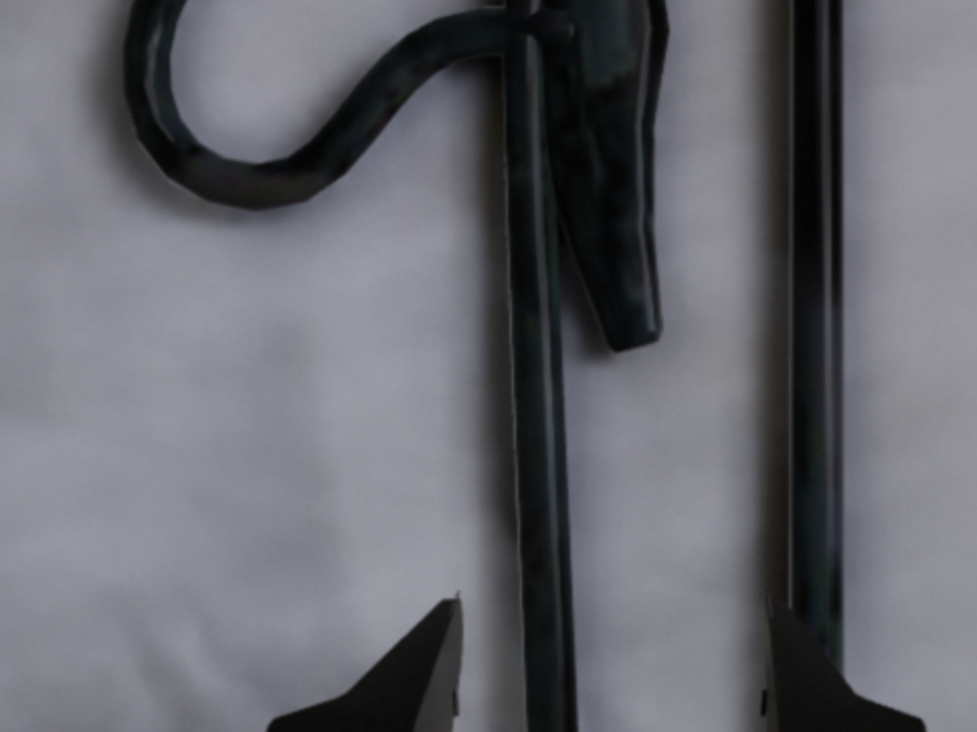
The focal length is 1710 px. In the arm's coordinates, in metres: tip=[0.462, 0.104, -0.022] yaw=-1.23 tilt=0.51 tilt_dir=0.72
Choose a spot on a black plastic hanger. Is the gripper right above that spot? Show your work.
Black plastic hanger: pixel (585, 114)
Spot straight below the gripper: (700, 595)
Error right in the picture ≈ -0.015 m
Error up in the picture ≈ 0.067 m
Picture right, in the arm's axes = (cos(yaw), sin(yaw)) = (cos(-1.23), sin(-1.23)) = (0.334, -0.942)
Picture up, in the arm's axes = (-sin(yaw), cos(yaw)) = (0.942, 0.334)
Move = error right × picture right + error up × picture up = -0.015 × (0.334, -0.942) + 0.067 × (0.942, 0.334) = (0.058, 0.037) m
Target = tip + move = (0.462, 0.104) + (0.058, 0.037) = (0.520, 0.141) m
Length of the move = √(0.058² + 0.037²) = 0.069 m
Lined up (within 0.02 m)? 0.069 ≥ 0.02, so no
